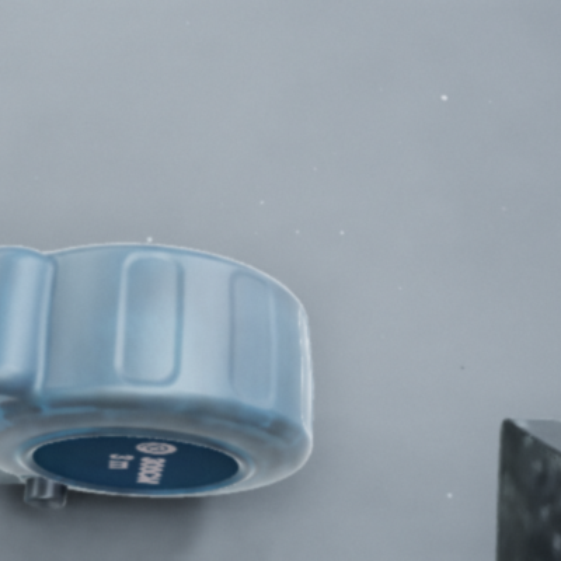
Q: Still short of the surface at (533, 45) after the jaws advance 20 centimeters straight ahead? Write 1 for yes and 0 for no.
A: 0
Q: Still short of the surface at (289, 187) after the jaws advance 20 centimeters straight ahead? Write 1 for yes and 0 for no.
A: 0
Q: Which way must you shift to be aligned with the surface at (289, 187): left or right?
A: Right, as far as I can tell.
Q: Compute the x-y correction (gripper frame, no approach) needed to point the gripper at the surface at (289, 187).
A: It's 1.2 inches to the right and 1.6 inches up.
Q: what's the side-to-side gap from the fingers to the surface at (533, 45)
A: From here, 3.9 inches to the right.
